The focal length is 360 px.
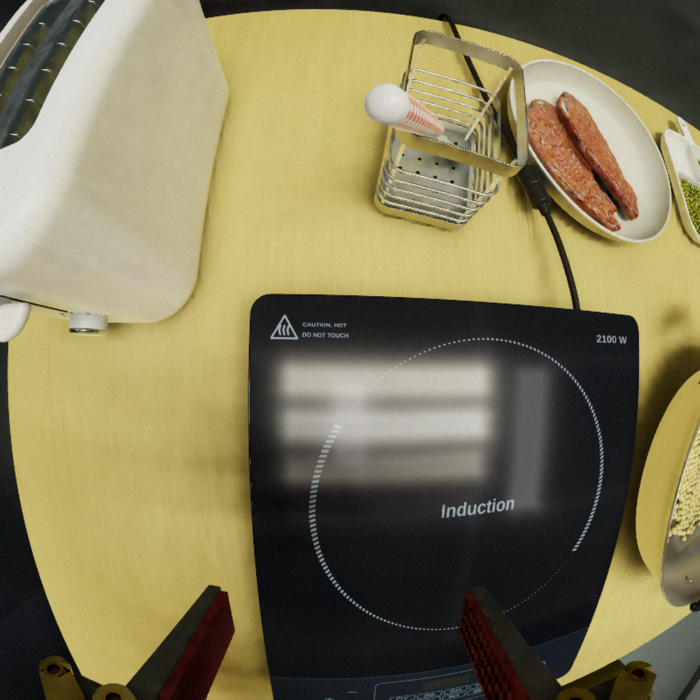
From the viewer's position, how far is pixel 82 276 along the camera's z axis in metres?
0.12

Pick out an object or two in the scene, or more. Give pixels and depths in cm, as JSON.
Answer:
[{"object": "silver steel pan", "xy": [656, 495], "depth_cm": 20.8}, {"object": "black power cord", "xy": [541, 195], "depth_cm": 23.0}, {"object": "meat slice", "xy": [567, 105], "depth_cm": 24.1}, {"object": "white divided dish", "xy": [679, 161], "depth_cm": 28.0}, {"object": "silver wire utensil basket", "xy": [431, 152], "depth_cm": 15.8}]

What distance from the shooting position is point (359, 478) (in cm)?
19.1

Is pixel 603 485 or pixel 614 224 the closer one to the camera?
pixel 603 485

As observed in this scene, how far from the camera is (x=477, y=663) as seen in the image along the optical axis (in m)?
0.08

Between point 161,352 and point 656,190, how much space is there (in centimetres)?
50.4

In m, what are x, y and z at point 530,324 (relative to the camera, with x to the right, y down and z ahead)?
(0.113, -0.016, 0.202)

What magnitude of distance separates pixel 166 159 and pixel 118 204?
5.5cm

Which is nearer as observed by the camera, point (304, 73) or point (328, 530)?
point (328, 530)

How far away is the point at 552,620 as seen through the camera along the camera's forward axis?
7.73 inches

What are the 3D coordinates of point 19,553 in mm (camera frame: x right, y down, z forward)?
(-693, 427, 424)

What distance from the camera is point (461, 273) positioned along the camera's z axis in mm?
253

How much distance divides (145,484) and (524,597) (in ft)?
0.98

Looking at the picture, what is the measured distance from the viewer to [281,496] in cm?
18.8

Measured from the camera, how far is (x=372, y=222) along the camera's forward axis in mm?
250

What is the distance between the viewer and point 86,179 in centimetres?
9.5

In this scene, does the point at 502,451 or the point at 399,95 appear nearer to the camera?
the point at 399,95

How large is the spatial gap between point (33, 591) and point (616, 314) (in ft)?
3.46
